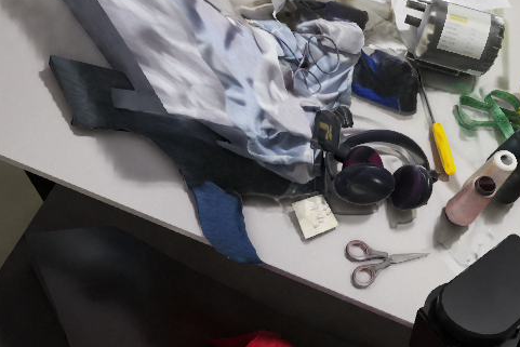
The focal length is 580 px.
Question: What is the longest measurement of the headphones (centimeters)? No need to be exact. Tell me briefly.
Answer: That's around 20 cm.

Question: The dark blue-grey garment at (x=189, y=144) — depth (centimeters)? No need to be exact. Tell me briefly.
Answer: I'd say 98 cm.

